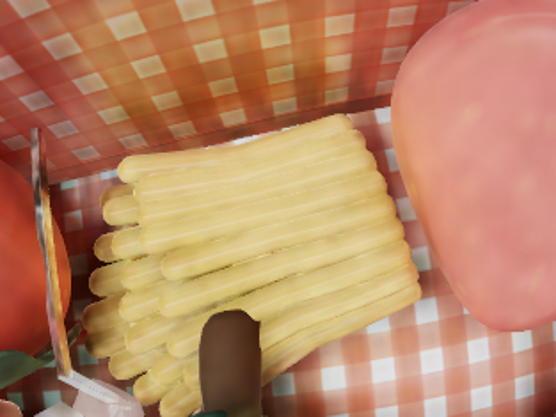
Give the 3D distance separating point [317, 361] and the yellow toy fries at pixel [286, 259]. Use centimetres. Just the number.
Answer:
2.7
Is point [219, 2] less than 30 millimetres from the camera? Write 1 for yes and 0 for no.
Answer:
0
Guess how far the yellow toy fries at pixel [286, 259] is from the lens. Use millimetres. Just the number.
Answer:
82
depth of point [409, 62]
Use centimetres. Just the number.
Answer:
6.9
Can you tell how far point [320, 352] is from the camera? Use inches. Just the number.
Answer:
3.8
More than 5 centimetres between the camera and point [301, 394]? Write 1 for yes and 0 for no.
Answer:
1
